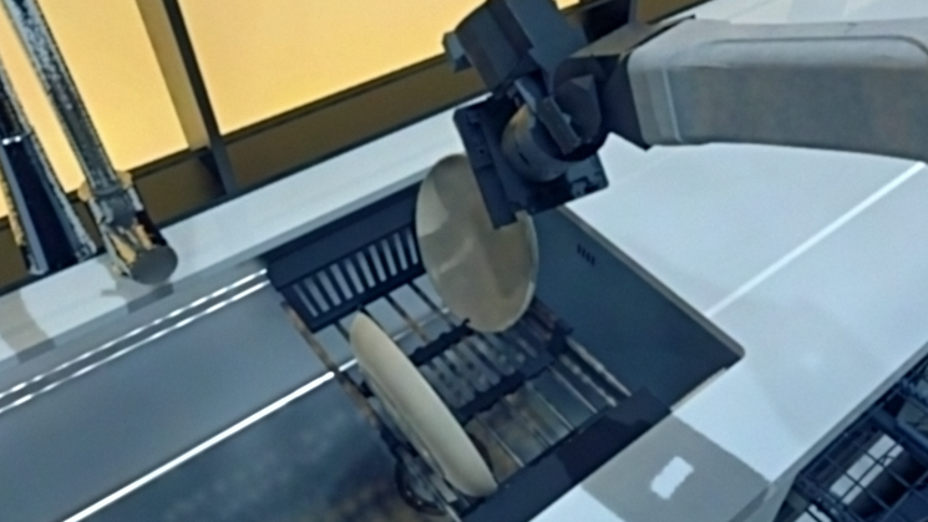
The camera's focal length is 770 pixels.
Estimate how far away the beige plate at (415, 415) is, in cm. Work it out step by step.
Real span ≈ 17.6 cm
Opposite edges: (351, 325), (483, 495)
Apparent span = √((483 − 351)² + (495 − 325)²) = 215 px
Distance = focal length × real span ÷ apparent span = 770 × 17.6 ÷ 215 = 63.0 cm
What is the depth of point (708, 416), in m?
0.667
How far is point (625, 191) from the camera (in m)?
0.882
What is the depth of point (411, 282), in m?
0.891
